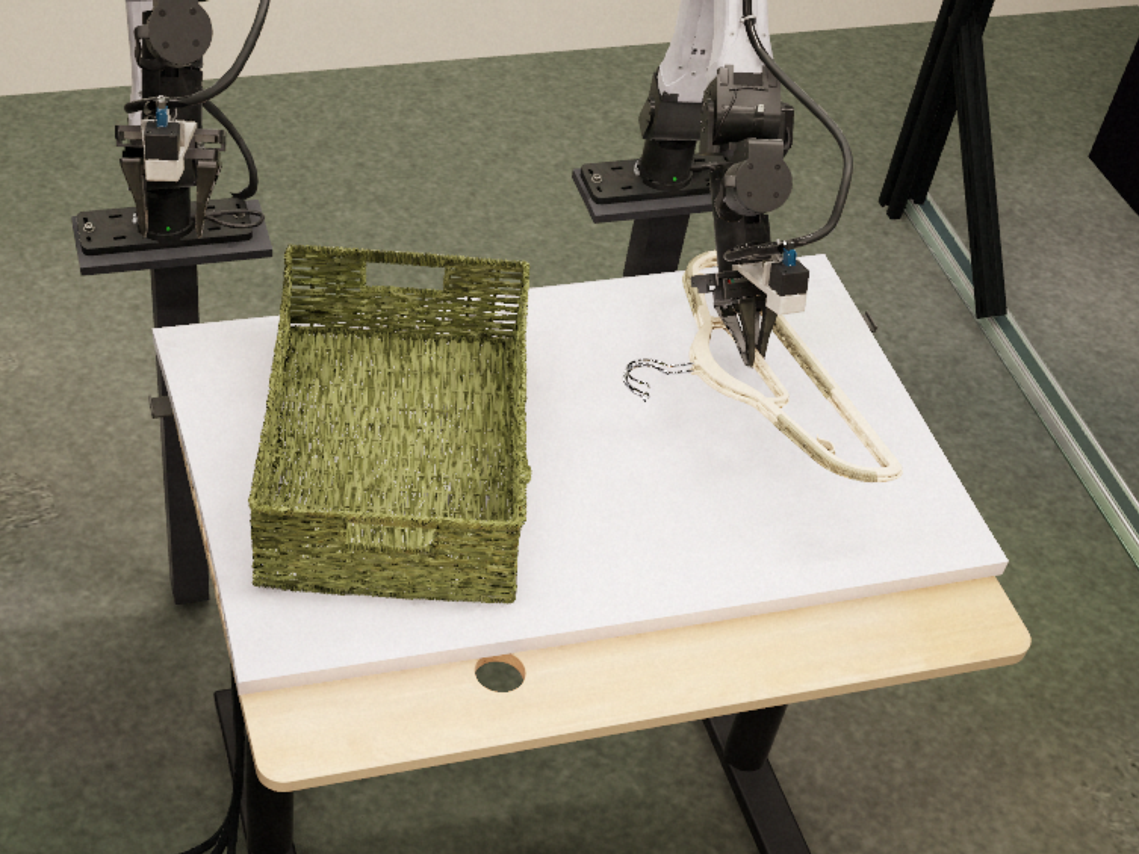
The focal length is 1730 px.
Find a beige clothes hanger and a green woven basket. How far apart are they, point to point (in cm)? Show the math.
Beige clothes hanger: pixel (850, 410), depth ~ 175.0 cm
Green woven basket: pixel (357, 358), depth ~ 190.8 cm
Offset in the image plane ~ 50.9 cm
Depth offset = 190.8 - 175.0 = 15.8 cm
Straight-line distance = sqrt(offset in the image plane**2 + depth offset**2) = sqrt(50.9**2 + 15.8**2) = 53.3 cm
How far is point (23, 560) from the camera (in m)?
2.56
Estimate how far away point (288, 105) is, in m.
3.36
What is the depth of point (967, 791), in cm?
238.6
